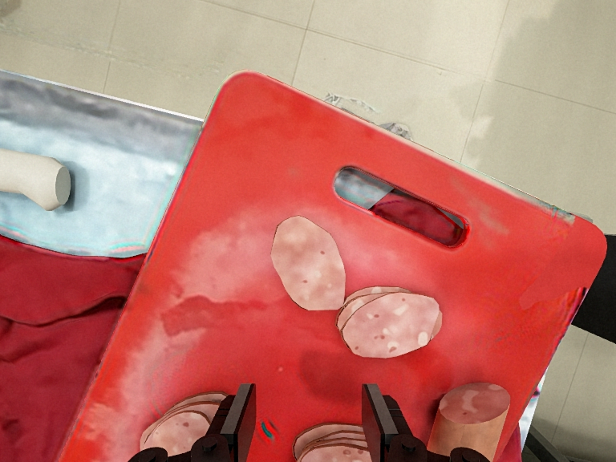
**In this picture, how far from the camera is the sausage slice located at (316, 287)?
(A) 12.2 in (B) 4.7 in (C) 7.6 in**
C

**Depth of the spot at pixel (119, 399) from the viewer?
(A) 3.7 in (B) 2.6 in (C) 5.4 in (D) 7.9 in**
D

**Tell me the distance from the camera to the spot at pixel (500, 391).
(A) 7.2 in (B) 12.7 in (C) 22.3 in**
A

**What's the range from the camera to the spot at pixel (53, 457)?
(A) 4.9 in (B) 8.5 in**
B

**What's the z-distance of the spot at pixel (95, 302) from the camera?
(A) 5.2 in (B) 11.9 in (C) 3.5 in (D) 7.9 in**
D

**Judging from the image, how far is the spot at pixel (119, 399) from the sausage slice located at (316, 287)?
(A) 5.8 in (B) 2.8 in**
A

**How far does the camera sit from the spot at pixel (73, 382)?
(A) 4.7 in (B) 8.3 in**
B

